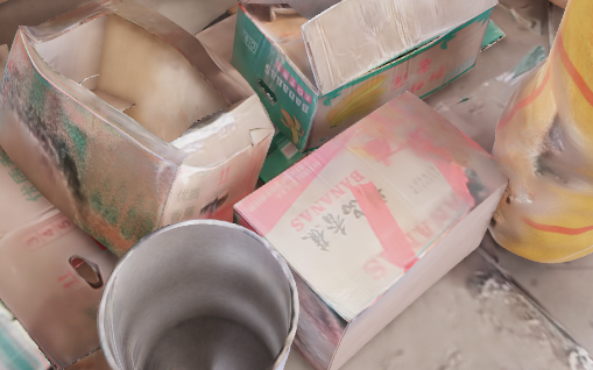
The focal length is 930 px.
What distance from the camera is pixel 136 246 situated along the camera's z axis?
137.7cm

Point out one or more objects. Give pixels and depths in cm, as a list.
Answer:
- open brown box (108, 154): 150.3 cm

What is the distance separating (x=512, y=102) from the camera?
61.49 inches

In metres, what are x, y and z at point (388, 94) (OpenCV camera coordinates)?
(0.175, -0.173, 1.810)

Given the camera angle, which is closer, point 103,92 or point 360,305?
point 360,305

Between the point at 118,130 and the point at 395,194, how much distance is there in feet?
1.492

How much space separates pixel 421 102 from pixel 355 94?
0.148 metres

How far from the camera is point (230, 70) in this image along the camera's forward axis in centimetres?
170.2

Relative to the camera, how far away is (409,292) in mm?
1628

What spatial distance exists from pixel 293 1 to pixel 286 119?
0.253 meters

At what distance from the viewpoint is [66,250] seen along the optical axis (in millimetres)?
1617

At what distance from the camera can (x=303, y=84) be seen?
170.5 cm

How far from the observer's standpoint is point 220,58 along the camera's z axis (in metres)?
1.711

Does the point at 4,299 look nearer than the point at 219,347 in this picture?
Yes

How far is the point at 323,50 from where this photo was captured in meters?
1.660

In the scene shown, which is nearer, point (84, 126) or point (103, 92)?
point (84, 126)

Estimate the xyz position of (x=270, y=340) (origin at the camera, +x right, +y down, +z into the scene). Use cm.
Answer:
(-4.4, 26.2, 158.4)

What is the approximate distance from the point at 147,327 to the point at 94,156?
0.300 meters
